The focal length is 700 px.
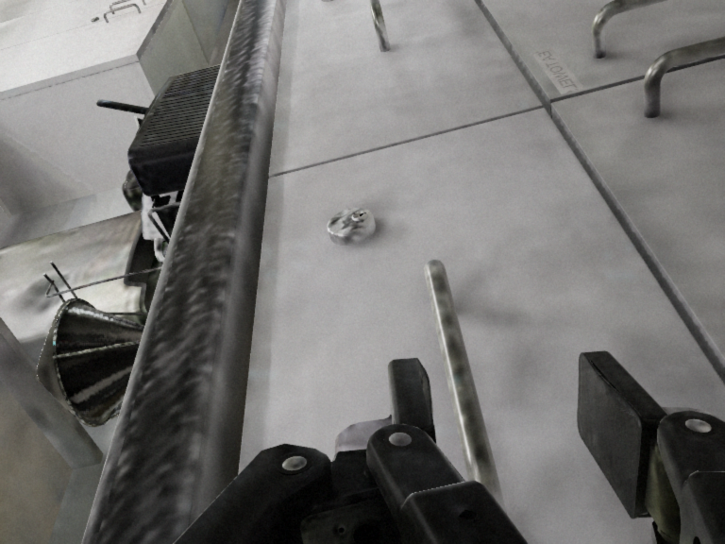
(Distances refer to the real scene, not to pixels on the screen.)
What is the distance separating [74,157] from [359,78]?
1586 mm

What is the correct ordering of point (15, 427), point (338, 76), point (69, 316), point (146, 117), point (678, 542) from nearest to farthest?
point (678, 542)
point (338, 76)
point (69, 316)
point (146, 117)
point (15, 427)

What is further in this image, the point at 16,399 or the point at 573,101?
the point at 16,399

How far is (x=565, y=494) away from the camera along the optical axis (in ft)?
0.658

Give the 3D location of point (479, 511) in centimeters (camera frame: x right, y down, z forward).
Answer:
(1.6, 3.2, 9.4)

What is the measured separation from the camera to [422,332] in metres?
0.268

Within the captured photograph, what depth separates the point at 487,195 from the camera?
331 millimetres

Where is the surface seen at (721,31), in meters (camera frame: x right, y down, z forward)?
(0.203, -0.136, 0.396)

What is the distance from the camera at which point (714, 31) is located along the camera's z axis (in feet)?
1.308

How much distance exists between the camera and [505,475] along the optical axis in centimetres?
21.0

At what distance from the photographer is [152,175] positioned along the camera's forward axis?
751mm

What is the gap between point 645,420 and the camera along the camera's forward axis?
5.16 inches

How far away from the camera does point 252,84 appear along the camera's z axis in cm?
49.7

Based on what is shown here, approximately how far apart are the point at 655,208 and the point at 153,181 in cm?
58.6

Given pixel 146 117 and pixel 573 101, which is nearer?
pixel 573 101

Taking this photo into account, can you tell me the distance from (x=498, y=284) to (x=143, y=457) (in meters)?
0.147

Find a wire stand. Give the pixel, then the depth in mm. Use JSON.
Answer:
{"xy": [81, 301], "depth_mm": 597}

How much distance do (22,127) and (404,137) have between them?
5.565 feet
